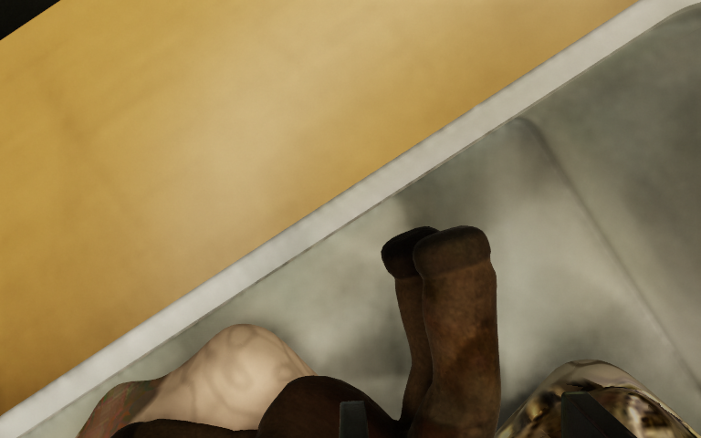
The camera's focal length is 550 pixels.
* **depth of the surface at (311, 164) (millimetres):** 284
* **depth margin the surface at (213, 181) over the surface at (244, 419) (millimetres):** 45
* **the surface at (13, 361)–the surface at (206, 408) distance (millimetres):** 126
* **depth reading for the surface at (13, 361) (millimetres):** 295
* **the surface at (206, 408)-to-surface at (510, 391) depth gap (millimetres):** 41
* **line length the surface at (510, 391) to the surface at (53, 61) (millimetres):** 290
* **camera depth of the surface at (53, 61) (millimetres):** 283
